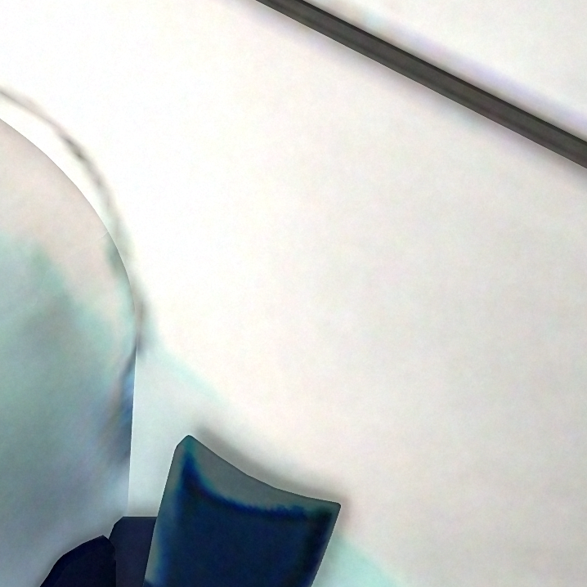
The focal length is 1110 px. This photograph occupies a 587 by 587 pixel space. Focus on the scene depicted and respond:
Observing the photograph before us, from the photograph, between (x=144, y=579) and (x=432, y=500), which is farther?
(x=144, y=579)

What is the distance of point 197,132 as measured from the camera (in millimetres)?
114

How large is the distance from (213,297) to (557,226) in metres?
0.046

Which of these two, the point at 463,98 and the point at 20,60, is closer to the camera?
the point at 463,98

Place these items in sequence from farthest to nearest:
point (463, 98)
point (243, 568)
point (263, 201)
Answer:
point (243, 568)
point (263, 201)
point (463, 98)

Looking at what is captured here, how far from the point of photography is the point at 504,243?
0.099 meters

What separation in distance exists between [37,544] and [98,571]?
2.1 cm

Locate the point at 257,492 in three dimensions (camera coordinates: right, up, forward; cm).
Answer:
(-0.5, -2.5, 13.8)

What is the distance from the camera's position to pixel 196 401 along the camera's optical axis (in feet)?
0.466

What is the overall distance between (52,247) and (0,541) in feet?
0.130

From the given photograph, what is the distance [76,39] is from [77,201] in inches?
0.84

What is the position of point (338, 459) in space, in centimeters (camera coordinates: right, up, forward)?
(0.5, -1.9, 13.1)

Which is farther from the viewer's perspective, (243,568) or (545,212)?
(243,568)

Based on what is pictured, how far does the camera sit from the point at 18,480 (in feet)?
0.442

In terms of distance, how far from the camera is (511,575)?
0.405ft

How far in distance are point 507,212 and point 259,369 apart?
1.71 inches

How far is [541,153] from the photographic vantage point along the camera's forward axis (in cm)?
9.1

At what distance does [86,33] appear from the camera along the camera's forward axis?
11.6 centimetres

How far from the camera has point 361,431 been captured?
0.125 m

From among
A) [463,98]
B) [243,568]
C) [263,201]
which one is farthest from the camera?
[243,568]

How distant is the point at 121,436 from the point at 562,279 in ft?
0.252

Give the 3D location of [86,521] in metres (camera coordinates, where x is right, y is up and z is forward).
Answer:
(-0.030, -0.033, 0.159)

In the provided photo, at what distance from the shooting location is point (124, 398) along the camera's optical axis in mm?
148
